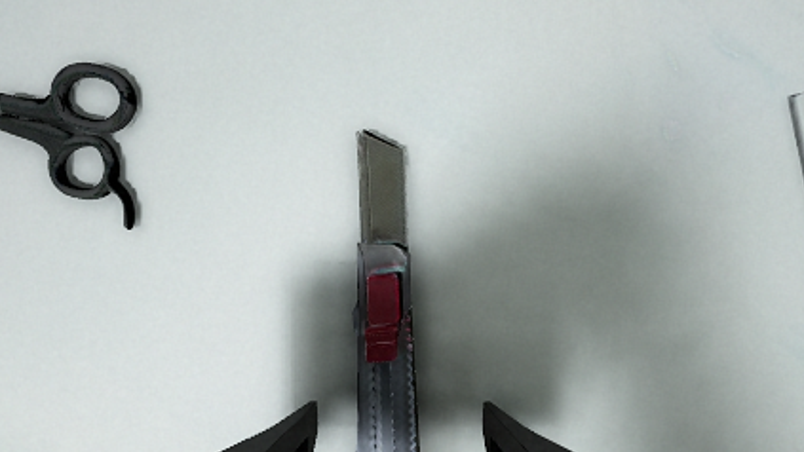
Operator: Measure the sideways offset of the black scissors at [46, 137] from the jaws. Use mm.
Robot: left: 149mm
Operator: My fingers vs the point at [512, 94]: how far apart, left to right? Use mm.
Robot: right: 50mm
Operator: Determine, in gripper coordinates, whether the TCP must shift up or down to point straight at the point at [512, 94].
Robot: up
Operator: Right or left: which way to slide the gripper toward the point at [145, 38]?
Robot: left
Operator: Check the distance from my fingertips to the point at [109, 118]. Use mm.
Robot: 176mm
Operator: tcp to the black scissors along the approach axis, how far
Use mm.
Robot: 21mm
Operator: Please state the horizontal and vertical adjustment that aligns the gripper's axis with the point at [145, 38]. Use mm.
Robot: left: 111mm, up: 159mm
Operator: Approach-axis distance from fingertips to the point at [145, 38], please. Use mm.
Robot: 36mm
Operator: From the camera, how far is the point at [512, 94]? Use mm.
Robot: 167mm
